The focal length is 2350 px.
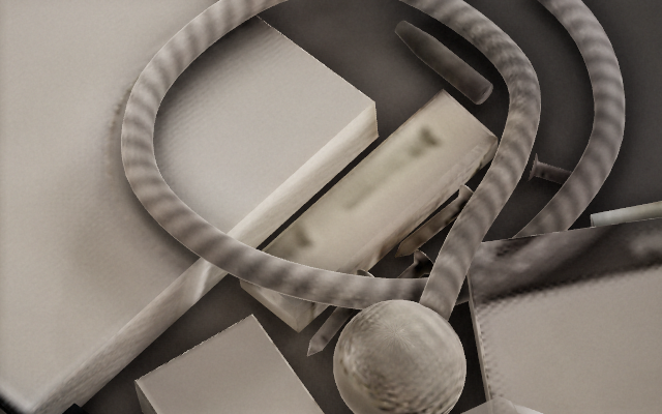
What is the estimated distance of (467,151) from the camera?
1.737 feet

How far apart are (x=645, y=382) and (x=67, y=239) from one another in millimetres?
130

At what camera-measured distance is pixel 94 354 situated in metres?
0.501

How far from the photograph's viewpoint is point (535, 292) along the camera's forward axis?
0.501 meters

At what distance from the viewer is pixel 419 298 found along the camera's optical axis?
506mm

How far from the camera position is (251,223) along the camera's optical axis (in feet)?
1.706

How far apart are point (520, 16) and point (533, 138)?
4.7cm

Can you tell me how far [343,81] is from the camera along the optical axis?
1.757ft

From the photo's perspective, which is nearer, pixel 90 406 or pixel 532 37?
pixel 90 406

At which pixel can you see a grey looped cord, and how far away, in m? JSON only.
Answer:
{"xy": [410, 360], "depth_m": 0.479}

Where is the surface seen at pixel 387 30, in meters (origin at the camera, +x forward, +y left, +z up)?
(0.560, -0.013, 0.042)

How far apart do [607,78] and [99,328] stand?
13.1cm

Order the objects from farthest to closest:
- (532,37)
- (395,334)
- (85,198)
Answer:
(532,37), (85,198), (395,334)

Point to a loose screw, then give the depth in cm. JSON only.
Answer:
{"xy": [455, 209], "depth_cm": 52.6}

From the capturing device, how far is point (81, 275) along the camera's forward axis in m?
0.512

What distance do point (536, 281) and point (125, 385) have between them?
0.092m

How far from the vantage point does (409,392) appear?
0.480m

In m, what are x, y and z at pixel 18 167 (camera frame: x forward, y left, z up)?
(0.529, 0.071, 0.009)

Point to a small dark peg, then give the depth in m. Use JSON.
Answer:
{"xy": [472, 89], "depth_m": 0.542}

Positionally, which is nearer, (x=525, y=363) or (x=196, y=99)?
(x=525, y=363)
